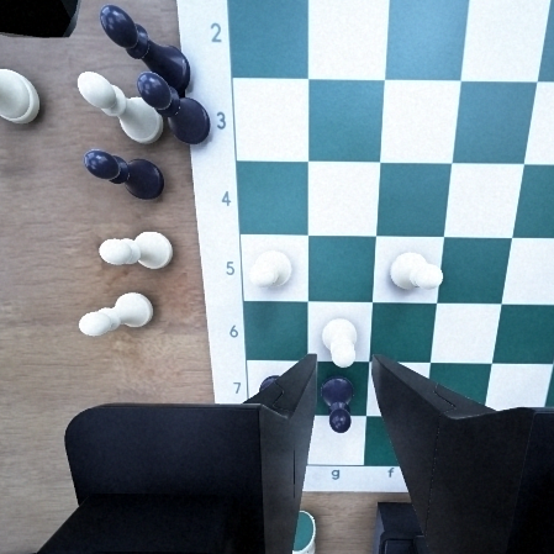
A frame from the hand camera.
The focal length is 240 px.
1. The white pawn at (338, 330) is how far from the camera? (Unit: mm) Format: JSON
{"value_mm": 128}
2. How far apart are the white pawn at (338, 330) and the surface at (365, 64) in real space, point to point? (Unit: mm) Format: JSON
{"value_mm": 136}
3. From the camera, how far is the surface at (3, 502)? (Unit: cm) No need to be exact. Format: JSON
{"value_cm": 21}
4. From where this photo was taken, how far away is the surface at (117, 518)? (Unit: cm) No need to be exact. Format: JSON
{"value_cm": 4}
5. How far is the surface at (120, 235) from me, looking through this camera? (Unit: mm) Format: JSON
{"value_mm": 161}
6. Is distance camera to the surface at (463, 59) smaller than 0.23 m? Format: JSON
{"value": true}
